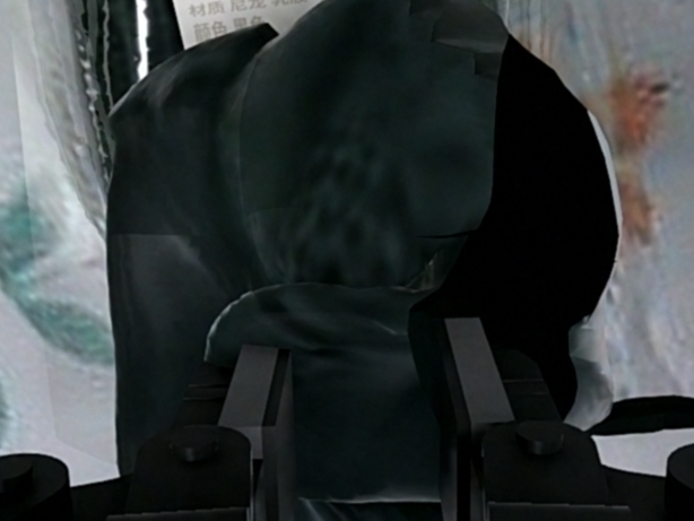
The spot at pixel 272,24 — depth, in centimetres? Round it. About 24 centimetres.
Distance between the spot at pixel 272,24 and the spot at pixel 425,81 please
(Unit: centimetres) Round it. About 9 centimetres.
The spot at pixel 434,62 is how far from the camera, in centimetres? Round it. About 16 centimetres.
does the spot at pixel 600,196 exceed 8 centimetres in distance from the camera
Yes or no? Yes.
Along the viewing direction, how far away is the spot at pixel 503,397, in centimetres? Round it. About 13 centimetres.
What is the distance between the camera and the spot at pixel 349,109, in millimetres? About 161 millimetres.
